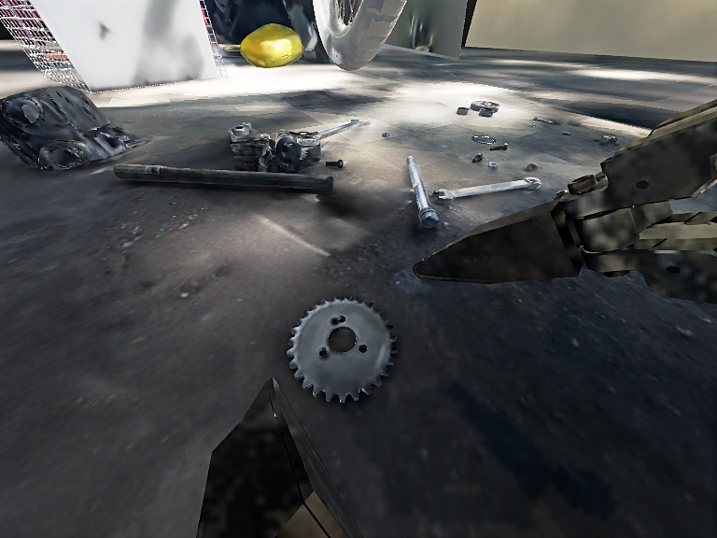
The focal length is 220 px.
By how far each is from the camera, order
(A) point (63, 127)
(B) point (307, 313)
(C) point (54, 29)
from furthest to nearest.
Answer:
(C) point (54, 29)
(A) point (63, 127)
(B) point (307, 313)

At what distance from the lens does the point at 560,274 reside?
6.5 cm

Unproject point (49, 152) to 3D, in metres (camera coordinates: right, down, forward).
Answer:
(-0.369, -0.139, 0.261)

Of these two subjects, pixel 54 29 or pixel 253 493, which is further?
pixel 54 29

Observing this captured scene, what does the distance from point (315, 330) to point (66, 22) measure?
3.210 ft

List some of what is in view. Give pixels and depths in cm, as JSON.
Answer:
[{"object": "shiny yellow bulb", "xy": [274, 42], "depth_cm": 109.1}, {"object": "long dark bar", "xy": [201, 176], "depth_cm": 24.6}, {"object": "silver combination spanner", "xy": [529, 182], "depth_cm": 26.6}, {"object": "white wire cage", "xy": [146, 53], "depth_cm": 64.0}, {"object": "motorcycle", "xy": [375, 29], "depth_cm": 38.0}, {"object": "grey sprocket", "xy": [315, 369], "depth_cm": 11.5}]

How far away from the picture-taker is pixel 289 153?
26.4 cm

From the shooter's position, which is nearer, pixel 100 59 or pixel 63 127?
pixel 63 127

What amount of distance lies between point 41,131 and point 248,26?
1671 mm

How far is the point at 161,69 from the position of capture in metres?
0.68

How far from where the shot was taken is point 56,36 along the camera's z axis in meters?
0.51

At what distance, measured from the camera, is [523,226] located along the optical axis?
66 millimetres

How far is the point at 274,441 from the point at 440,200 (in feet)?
0.83

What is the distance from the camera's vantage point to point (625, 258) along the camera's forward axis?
54mm

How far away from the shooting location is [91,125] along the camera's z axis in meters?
0.29

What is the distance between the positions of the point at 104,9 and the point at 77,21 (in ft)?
0.25

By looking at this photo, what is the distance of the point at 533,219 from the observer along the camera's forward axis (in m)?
0.06

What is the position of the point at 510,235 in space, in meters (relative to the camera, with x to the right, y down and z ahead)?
(0.048, -0.011, 0.070)
